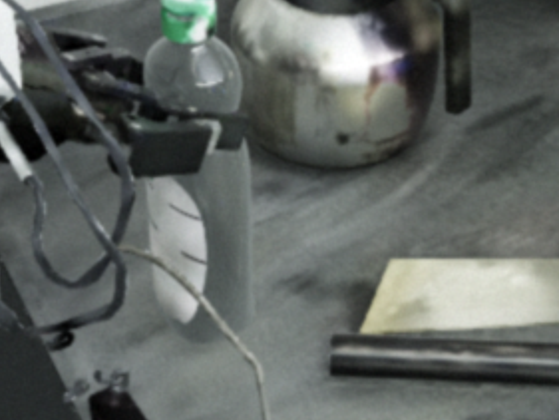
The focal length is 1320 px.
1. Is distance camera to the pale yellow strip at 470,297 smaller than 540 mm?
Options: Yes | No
No
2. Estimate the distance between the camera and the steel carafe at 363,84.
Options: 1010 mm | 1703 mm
1010 mm
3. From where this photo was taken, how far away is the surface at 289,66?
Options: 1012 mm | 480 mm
1012 mm
